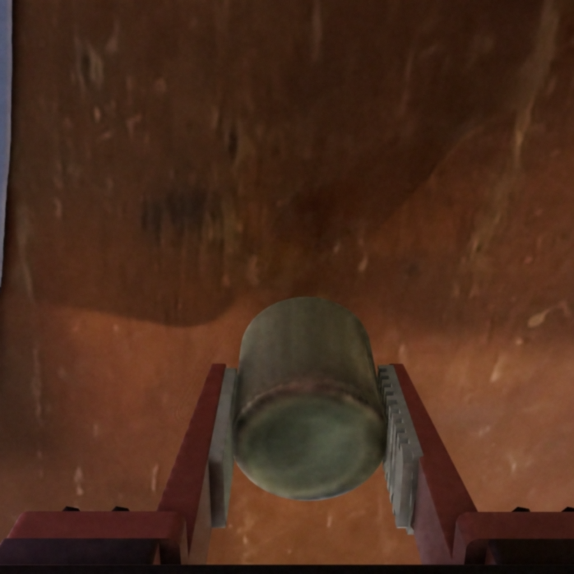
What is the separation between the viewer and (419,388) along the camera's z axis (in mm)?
233

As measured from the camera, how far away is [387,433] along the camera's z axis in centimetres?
15.3

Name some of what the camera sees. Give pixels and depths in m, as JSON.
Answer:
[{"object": "grey-green thread spool", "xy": [322, 414], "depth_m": 0.150}]

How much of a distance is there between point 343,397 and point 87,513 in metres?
0.065

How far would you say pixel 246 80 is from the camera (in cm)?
18.1

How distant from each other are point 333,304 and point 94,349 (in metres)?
0.093

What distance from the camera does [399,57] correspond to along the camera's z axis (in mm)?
178

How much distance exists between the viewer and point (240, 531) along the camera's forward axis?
0.879ft

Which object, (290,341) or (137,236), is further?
(137,236)

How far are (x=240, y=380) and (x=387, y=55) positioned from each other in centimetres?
9.7

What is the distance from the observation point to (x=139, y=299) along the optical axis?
0.215m

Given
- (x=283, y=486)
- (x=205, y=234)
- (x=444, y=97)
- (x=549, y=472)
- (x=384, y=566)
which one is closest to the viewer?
(x=384, y=566)

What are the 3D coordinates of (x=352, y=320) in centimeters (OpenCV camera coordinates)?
(1.8, 0.9, 17.9)

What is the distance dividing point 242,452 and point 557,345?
0.126 meters

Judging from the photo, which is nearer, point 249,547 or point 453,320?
point 453,320

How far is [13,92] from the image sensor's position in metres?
0.183

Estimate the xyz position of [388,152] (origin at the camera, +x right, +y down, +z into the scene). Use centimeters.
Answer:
(3.0, -4.0, 19.1)

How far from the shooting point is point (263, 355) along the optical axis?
0.162 metres
